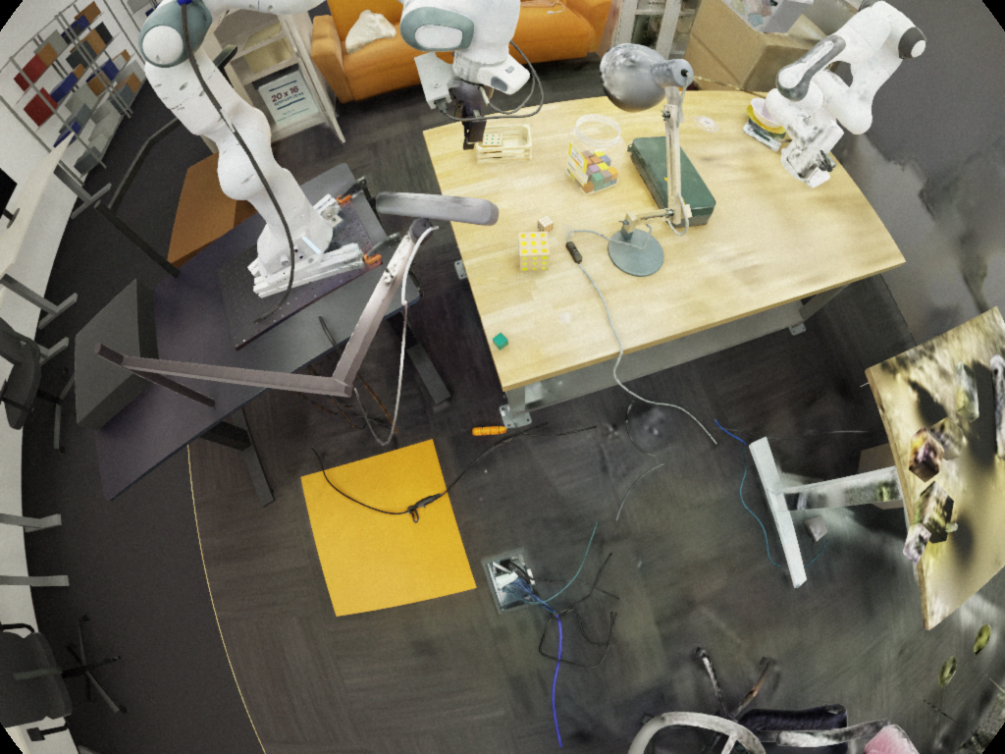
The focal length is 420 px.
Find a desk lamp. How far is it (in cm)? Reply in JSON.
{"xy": [640, 79], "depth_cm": 60.8}
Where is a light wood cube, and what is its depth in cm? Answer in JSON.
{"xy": [538, 260], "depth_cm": 95.4}
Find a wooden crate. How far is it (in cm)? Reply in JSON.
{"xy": [514, 144], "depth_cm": 114.2}
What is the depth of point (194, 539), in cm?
150.2
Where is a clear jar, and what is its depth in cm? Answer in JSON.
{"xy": [599, 167], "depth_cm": 97.0}
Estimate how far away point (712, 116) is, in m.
1.187
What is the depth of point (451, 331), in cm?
175.0
